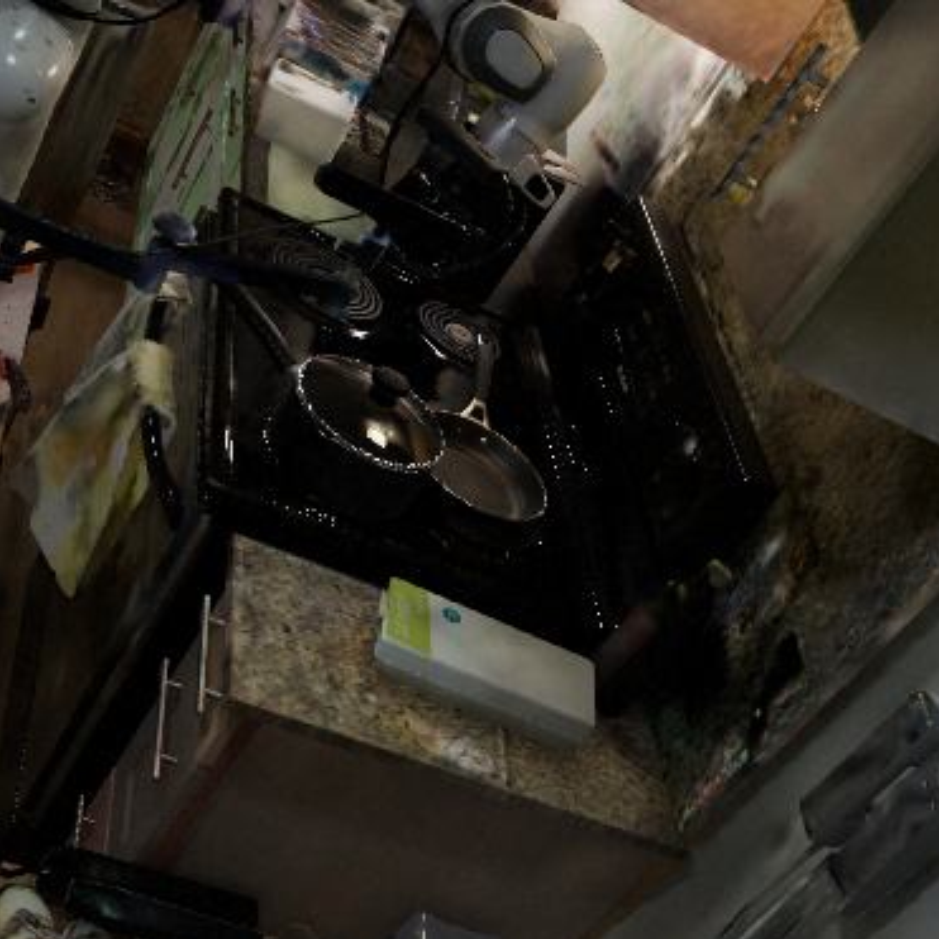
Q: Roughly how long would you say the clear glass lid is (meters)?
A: 0.20 metres
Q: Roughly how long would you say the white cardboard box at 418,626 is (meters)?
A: 0.29 metres
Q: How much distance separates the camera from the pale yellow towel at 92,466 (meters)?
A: 2.04 metres
